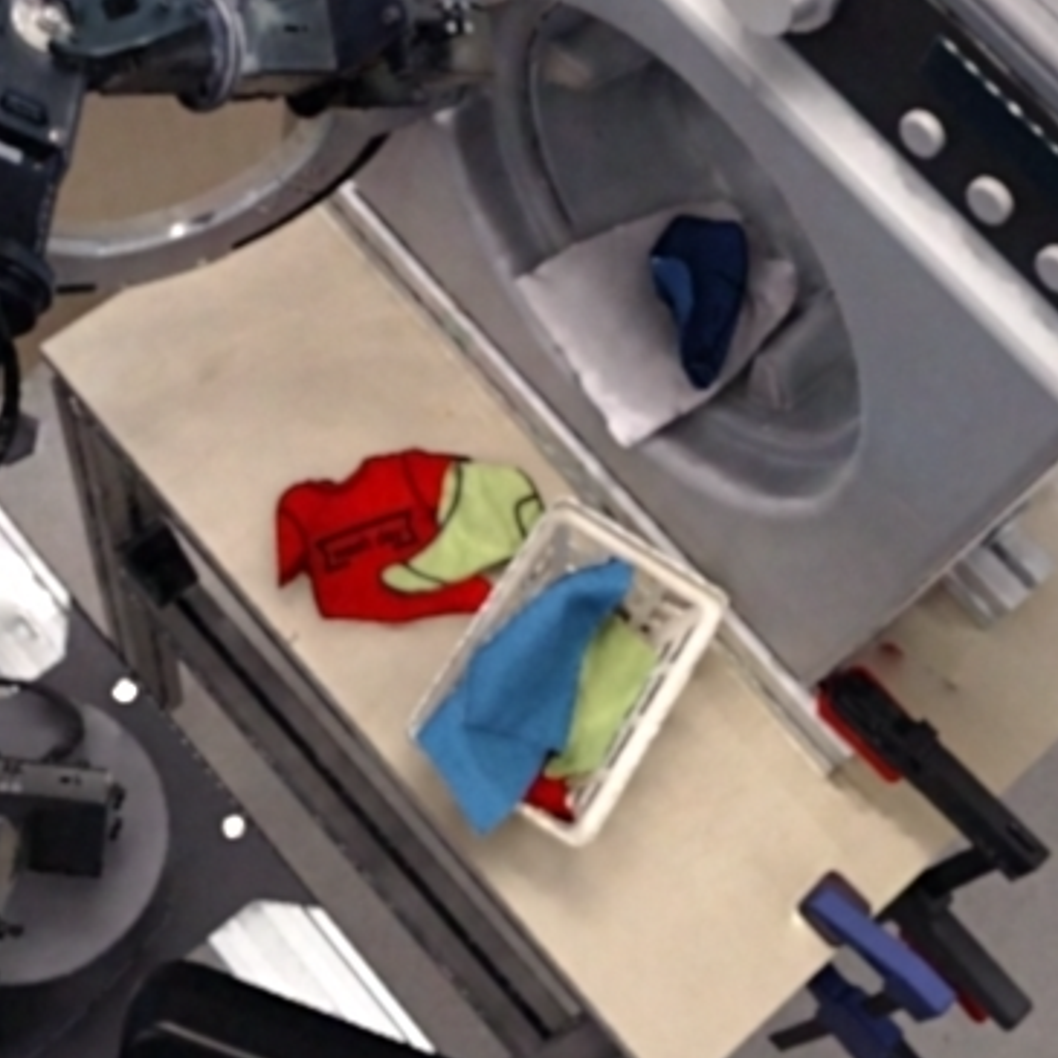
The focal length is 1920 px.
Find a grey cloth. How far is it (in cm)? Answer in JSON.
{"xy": [636, 392], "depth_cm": 92.9}
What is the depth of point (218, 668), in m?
1.23
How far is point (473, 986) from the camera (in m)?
1.16
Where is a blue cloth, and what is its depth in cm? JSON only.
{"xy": [482, 746], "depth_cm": 88.8}
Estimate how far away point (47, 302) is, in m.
0.53
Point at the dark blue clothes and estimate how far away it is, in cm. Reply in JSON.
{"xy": [702, 273], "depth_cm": 95.1}
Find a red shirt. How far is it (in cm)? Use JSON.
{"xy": [392, 526], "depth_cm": 98.9}
